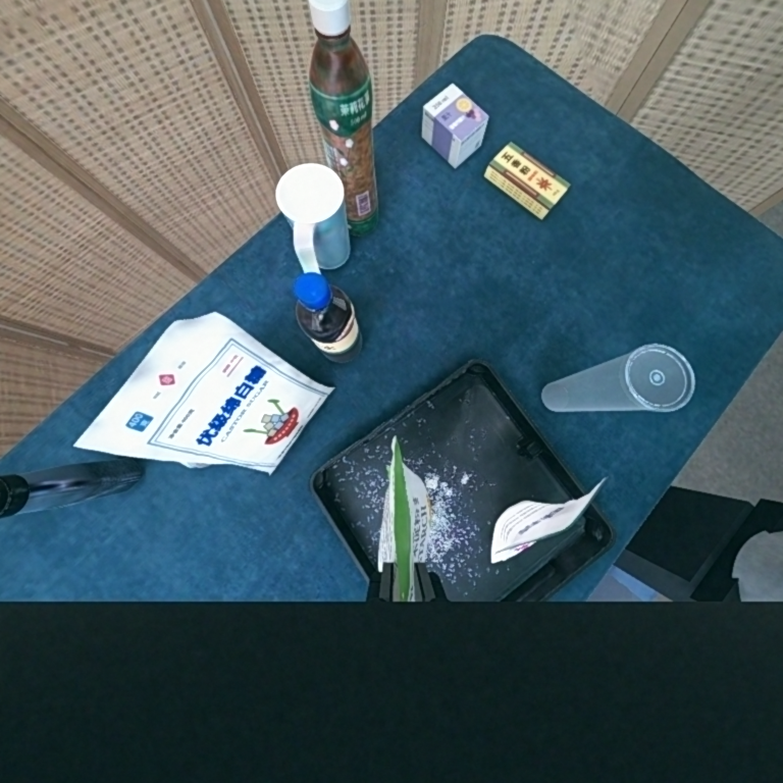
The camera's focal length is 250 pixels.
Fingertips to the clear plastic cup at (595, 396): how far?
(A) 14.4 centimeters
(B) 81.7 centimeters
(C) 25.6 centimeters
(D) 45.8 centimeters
(C) 25.6 centimeters
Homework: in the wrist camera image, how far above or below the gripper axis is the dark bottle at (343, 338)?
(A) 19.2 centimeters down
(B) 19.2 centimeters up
(B) 19.2 centimeters up
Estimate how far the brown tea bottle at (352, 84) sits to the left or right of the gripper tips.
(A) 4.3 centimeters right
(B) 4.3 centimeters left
(B) 4.3 centimeters left
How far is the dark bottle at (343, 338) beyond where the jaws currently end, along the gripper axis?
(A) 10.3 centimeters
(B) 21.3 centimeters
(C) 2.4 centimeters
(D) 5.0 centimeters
(A) 10.3 centimeters
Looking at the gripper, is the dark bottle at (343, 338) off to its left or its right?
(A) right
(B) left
(B) left
